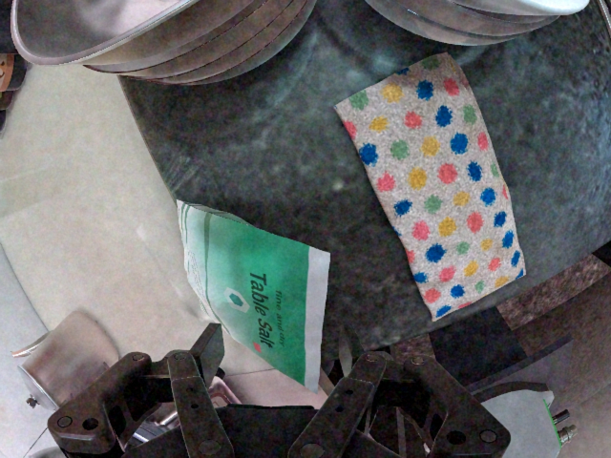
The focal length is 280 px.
[request] For this image, determine the depth of the brownish-grey bowl located at column 283, row 38. Give it in metres.
[reply] 0.123 metres
[request] Can you measure point column 240, row 26 to the brownish-grey bowl located at column 283, row 38 in metres?
[reply] 0.044 metres
[request] What is the distance between the camera and the polka dot cloth located at column 441, row 236 in metres?
[reply] 0.191 metres
[request] Camera distance of point column 137, row 320 in metres?
[reply] 0.301 metres
